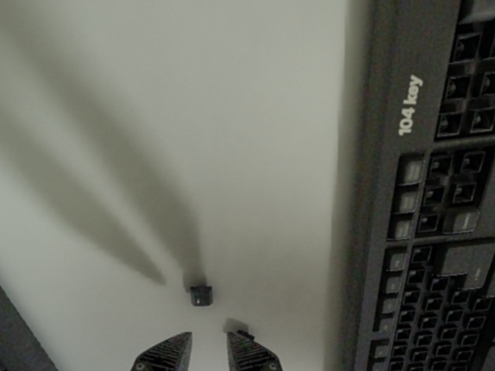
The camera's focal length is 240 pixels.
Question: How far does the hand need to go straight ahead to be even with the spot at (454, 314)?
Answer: 9 mm

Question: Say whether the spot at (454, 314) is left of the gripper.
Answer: no

